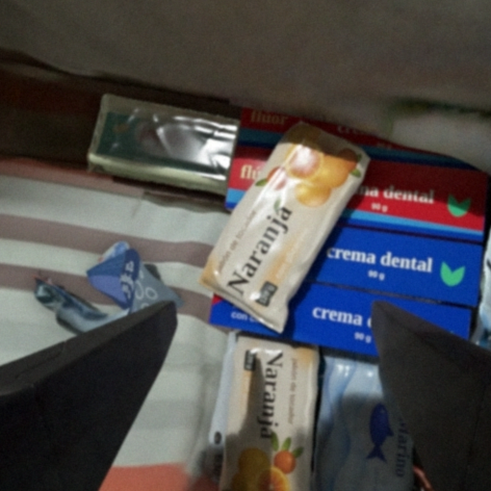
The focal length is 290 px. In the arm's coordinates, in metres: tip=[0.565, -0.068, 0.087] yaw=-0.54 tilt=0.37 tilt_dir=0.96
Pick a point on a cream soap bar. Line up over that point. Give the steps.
Cream soap bar: pixel (270, 483)
Where the gripper would land: (276, 299)
Offset right in the image ≈ -0.002 m
Offset up in the image ≈ -0.113 m
Image right, in the arm's axes = (cos(yaw), sin(yaw)) = (cos(-0.54), sin(-0.54)) = (0.858, -0.514)
Image up, in the arm's axes = (-sin(yaw), cos(yaw)) = (0.514, 0.858)
Move = offset right × image right + offset up × image up = -0.002 × (0.858, -0.514) + (-0.113) × (0.514, 0.858) = (-0.060, -0.096) m
Goal = tip + move = (0.565, -0.068) + (-0.060, -0.096) = (0.505, -0.164) m
Distance to move = √((-0.060)² + (-0.096)²) = 0.113 m
Already lined up (within 0.02 m)? 0.113 ≥ 0.02, so no
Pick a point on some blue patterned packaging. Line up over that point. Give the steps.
Blue patterned packaging: pixel (117, 266)
Where the gripper would land: (276, 299)
Offset right in the image ≈ -0.127 m
Offset up in the image ≈ 0.017 m
Image right, in the arm's axes = (cos(yaw), sin(yaw)) = (cos(-0.54), sin(-0.54)) = (0.858, -0.514)
Image up, in the arm's axes = (-sin(yaw), cos(yaw)) = (0.514, 0.858)
Move = offset right × image right + offset up × image up = -0.127 × (0.858, -0.514) + 0.017 × (0.514, 0.858) = (-0.100, 0.080) m
Goal = tip + move = (0.565, -0.068) + (-0.100, 0.080) = (0.465, 0.012) m
Distance to move = √((-0.100)² + 0.080²) = 0.128 m
Already lined up (within 0.02 m)? 0.128 ≥ 0.02, so no
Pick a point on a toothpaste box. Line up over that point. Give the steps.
Toothpaste box: pixel (440, 264)
Where the gripper would land: (276, 299)
Offset right in the image ≈ 0.095 m
Offset up in the image ≈ 0.018 m
Image right, in the arm's axes = (cos(yaw), sin(yaw)) = (cos(-0.54), sin(-0.54)) = (0.858, -0.514)
Image up, in the arm's axes = (-sin(yaw), cos(yaw)) = (0.514, 0.858)
Move = offset right × image right + offset up × image up = 0.095 × (0.858, -0.514) + 0.018 × (0.514, 0.858) = (0.091, -0.033) m
Goal = tip + move = (0.565, -0.068) + (0.091, -0.033) = (0.656, -0.101) m
Distance to move = √(0.091² + (-0.033)²) = 0.097 m
Already lined up (within 0.02 m)? 0.097 ≥ 0.02, so no
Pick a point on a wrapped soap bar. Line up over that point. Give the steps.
Wrapped soap bar: pixel (206, 139)
Where the gripper would land: (276, 299)
Offset right in the image ≈ -0.056 m
Offset up in the image ≈ 0.116 m
Image right, in the arm's axes = (cos(yaw), sin(yaw)) = (cos(-0.54), sin(-0.54)) = (0.858, -0.514)
Image up, in the arm's axes = (-sin(yaw), cos(yaw)) = (0.514, 0.858)
Move = offset right × image right + offset up × image up = -0.056 × (0.858, -0.514) + 0.116 × (0.514, 0.858) = (0.012, 0.128) m
Goal = tip + move = (0.565, -0.068) + (0.012, 0.128) = (0.577, 0.060) m
Distance to move = √(0.012² + 0.128²) = 0.129 m
Already lined up (within 0.02 m)? 0.129 ≥ 0.02, so no
